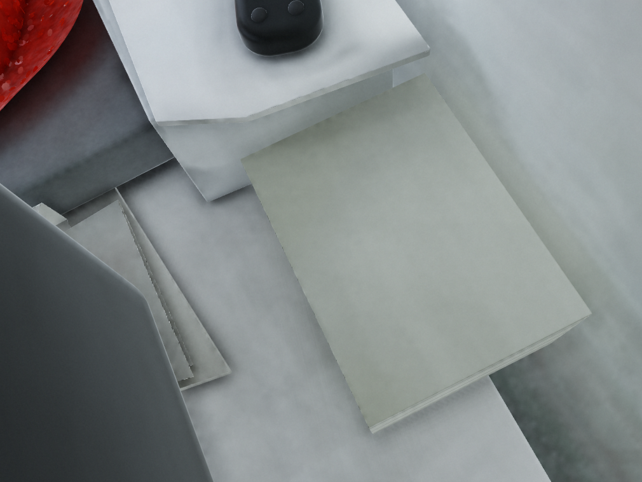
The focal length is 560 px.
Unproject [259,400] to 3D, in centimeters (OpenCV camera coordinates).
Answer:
(-3.2, 8.1, 28.3)

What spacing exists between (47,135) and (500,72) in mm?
240

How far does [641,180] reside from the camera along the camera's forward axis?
0.598 feet

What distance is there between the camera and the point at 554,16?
18.1 centimetres

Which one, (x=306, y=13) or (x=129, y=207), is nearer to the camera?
(x=306, y=13)

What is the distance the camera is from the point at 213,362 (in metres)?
0.286

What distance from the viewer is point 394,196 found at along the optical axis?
9.72 inches

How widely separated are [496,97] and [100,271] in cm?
17.7

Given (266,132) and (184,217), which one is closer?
(266,132)

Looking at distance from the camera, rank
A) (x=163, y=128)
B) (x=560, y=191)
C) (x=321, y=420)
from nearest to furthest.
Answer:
(x=560, y=191)
(x=163, y=128)
(x=321, y=420)

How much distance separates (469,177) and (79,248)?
0.530ft

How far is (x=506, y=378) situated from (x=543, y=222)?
23.7 centimetres

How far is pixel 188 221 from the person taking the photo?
325mm

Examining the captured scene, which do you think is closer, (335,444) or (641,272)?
(641,272)

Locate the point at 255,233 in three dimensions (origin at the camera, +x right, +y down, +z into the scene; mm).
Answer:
(-38, -5, 317)

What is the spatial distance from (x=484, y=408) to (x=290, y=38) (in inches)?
7.64

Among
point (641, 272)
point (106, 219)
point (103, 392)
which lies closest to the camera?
point (103, 392)

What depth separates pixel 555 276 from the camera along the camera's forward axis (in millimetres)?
226

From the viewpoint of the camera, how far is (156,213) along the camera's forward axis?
0.330 m

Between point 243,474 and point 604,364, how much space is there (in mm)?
186

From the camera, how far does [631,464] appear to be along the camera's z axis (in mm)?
307

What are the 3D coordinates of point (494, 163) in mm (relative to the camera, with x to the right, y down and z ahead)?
(87, -39, 277)

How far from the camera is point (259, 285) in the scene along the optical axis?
1.002ft
